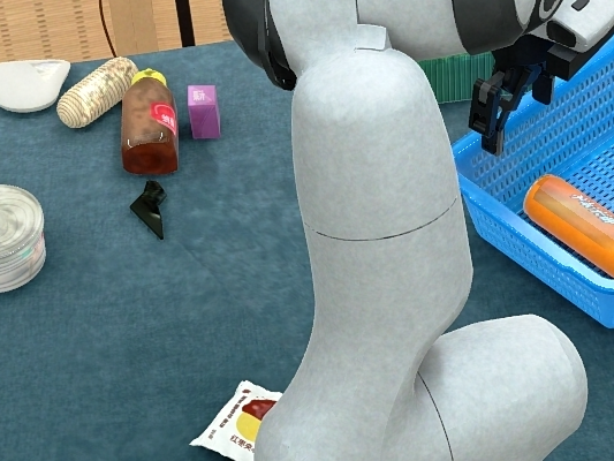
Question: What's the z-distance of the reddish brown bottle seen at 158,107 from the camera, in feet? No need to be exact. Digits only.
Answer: 7

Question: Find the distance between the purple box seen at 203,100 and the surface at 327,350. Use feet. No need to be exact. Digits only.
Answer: 3

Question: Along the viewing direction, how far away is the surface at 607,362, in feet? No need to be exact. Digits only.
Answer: 6

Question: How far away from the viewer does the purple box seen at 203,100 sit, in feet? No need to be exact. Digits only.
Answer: 7

